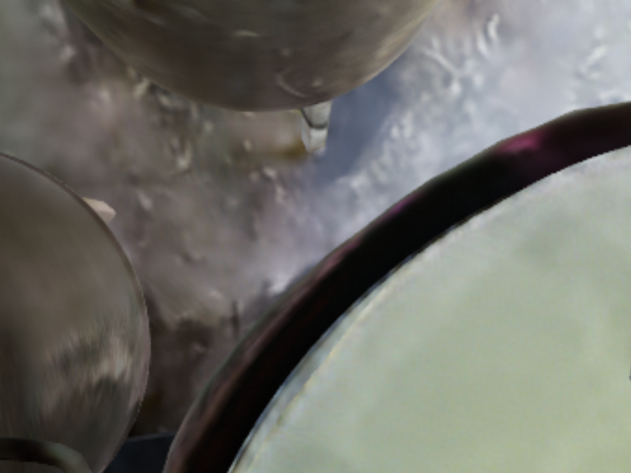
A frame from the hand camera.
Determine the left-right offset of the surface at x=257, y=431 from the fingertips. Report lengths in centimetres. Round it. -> 2 cm to the left
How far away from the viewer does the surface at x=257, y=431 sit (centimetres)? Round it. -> 23 cm
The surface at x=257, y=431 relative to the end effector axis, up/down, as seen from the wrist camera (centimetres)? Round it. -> 10 cm down
